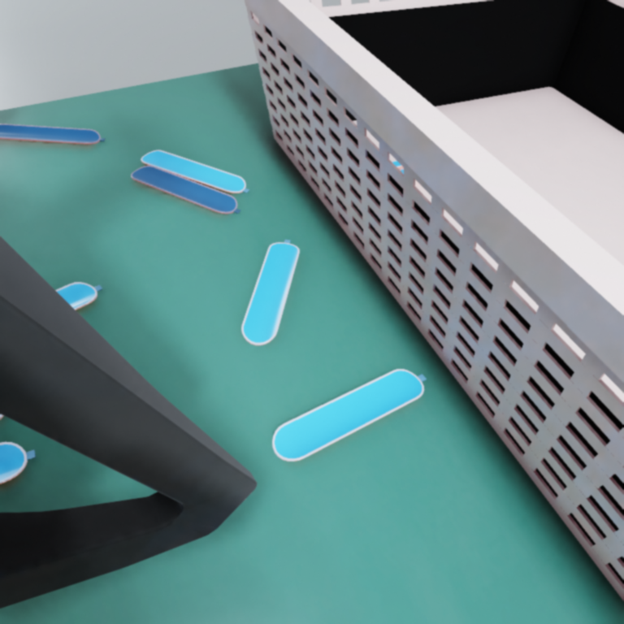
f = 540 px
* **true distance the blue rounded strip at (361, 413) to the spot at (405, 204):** 75 millimetres.
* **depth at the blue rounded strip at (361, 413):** 193 millimetres.
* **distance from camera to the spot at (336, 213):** 264 millimetres.
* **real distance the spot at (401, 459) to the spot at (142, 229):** 158 millimetres.
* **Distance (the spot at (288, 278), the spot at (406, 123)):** 101 millimetres.
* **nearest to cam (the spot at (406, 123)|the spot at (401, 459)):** The spot at (406, 123).
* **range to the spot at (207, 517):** 96 millimetres.
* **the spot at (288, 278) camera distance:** 236 millimetres.
